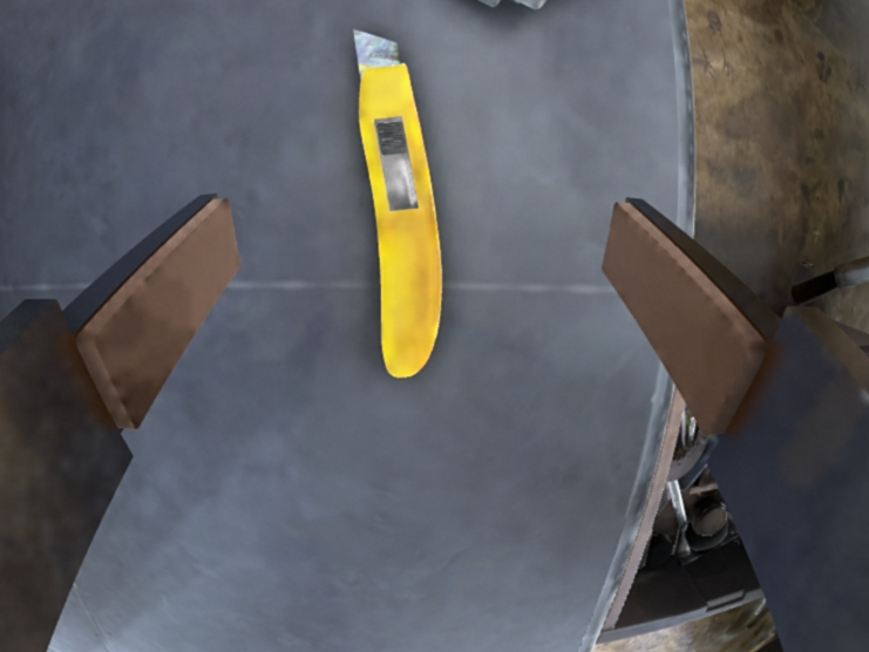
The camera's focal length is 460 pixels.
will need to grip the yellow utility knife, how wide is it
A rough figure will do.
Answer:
0.02 m
